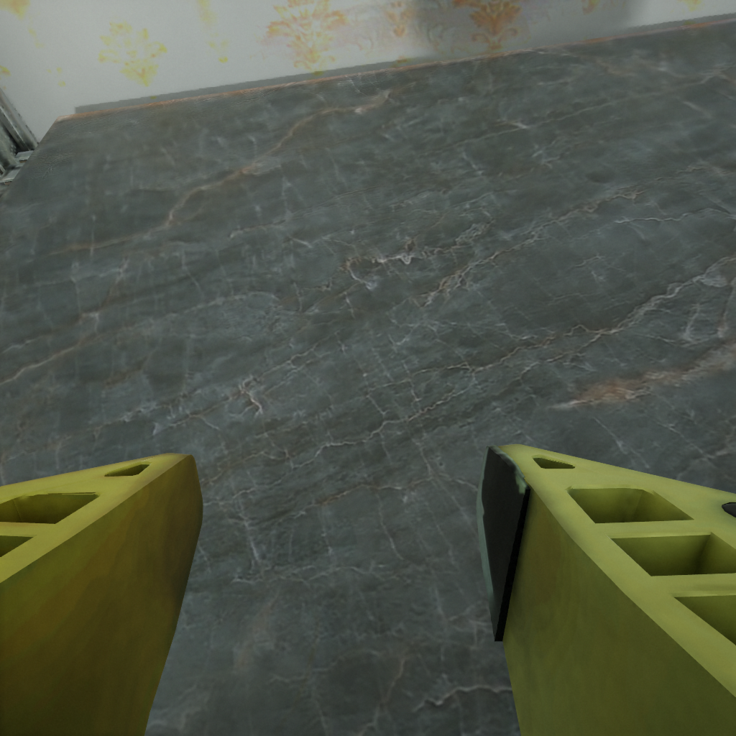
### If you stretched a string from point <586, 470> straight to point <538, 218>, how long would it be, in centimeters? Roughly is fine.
24 centimeters

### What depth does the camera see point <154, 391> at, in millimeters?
256 millimeters

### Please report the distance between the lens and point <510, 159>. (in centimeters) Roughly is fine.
32 centimeters

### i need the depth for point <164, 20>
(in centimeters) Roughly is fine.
42 centimeters

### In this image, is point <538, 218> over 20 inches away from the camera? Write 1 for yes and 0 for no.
0

